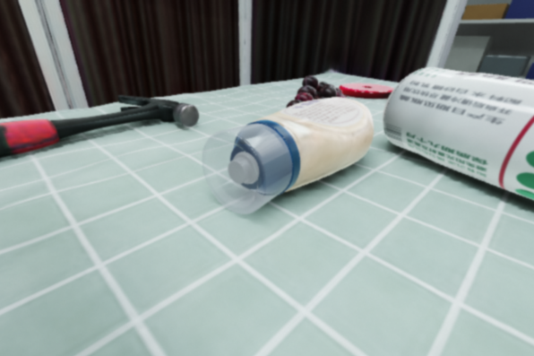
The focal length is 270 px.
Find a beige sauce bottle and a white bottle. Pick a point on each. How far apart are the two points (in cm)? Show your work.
Beige sauce bottle: pixel (312, 134), depth ≈ 16.1 cm
White bottle: pixel (520, 130), depth ≈ 15.7 cm
Difference across the image ≈ 12.0 cm
Depth difference = 16.1 - 15.7 = 0.4 cm
Straight-line distance = sqrt(difference across the image^2 + depth difference^2) = sqrt(12.0^2 + 0.4^2) = 12.0 cm
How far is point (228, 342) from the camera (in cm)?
9.2
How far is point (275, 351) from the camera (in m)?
0.089
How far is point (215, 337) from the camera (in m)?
0.093
